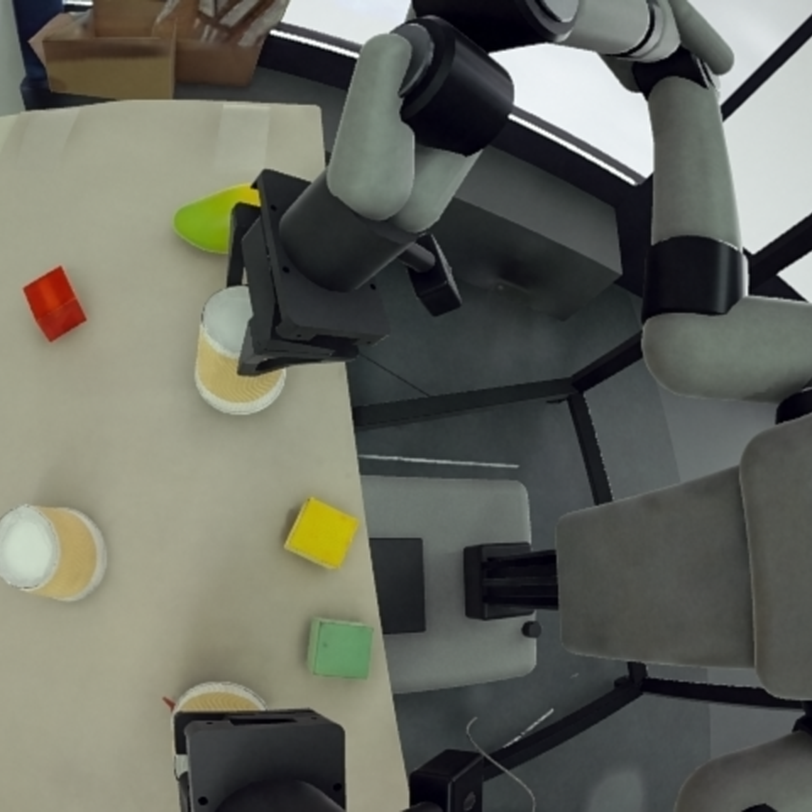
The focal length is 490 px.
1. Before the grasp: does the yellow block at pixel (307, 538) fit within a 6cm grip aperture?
yes
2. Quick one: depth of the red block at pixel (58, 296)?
32.2cm
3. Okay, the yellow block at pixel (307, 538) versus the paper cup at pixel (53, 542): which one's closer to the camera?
the paper cup
